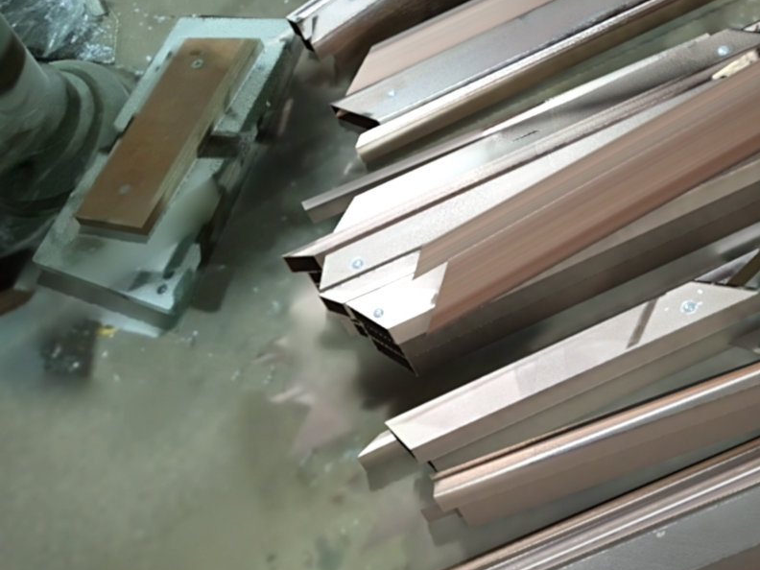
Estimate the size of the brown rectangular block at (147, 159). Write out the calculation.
True size ≈ 18.8 cm
Edges: (105, 229), (223, 37)
Size in pixels = √((223 - 105)² + (229 - 37)²) = 225 px
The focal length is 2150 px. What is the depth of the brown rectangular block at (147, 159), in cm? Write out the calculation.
Depth = focal length × true size / size in pixels = 2150 × 18.8 / 225 = 179.6 cm
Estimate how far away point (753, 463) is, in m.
1.41
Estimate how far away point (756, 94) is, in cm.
149.6
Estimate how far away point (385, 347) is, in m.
1.57
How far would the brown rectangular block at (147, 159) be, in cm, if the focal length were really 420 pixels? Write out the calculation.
Depth = focal length × true size / size in pixels = 420 × 18.8 / 225 = 35.1 cm
